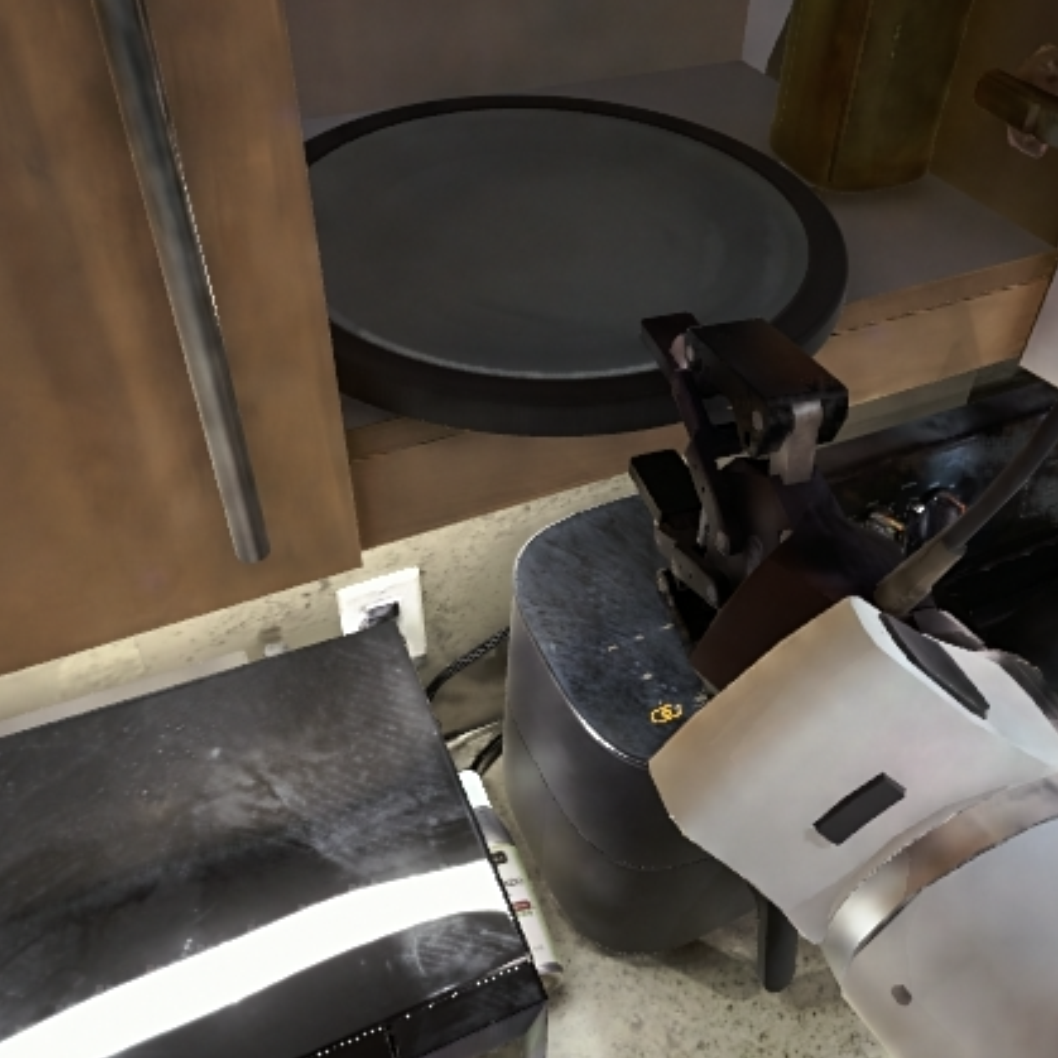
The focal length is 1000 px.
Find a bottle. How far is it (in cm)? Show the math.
Pixel: (854, 16)
Endpoints: (793, 4), (964, 32)
Apparent size = √((964 − 793)² + (32 − 4)²) = 173 px
Actual size ≈ 9.1 cm
Distance = focal length × actual size / apparent size = 1000 × 9.1 / 173 = 52.6 cm
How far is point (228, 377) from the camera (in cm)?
31.0
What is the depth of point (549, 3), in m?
0.65
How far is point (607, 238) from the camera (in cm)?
50.3
